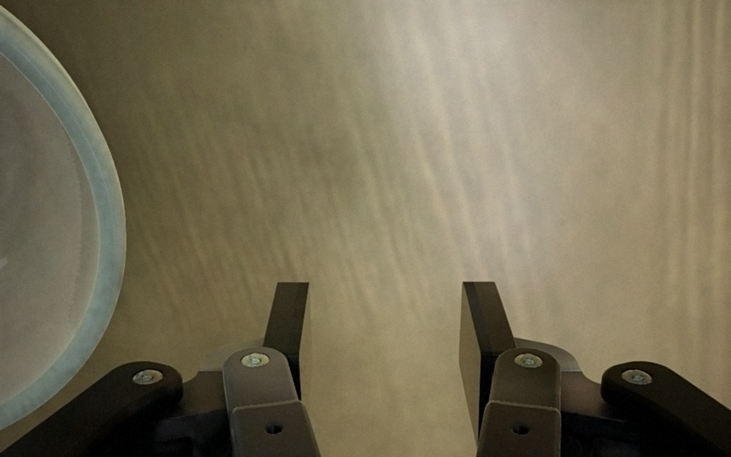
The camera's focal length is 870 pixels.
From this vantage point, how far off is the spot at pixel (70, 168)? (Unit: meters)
About 0.237 meters from the camera.

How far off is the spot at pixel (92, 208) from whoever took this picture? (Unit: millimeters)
Close to 227 millimeters.

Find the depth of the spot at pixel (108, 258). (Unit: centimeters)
It's roughly 20.6 centimeters from the lens.

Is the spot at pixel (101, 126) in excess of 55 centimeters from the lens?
no

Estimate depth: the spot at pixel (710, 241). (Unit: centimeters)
About 30.7 centimeters from the camera.

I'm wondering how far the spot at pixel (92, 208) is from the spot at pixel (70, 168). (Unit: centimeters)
approx 1.7 centimeters

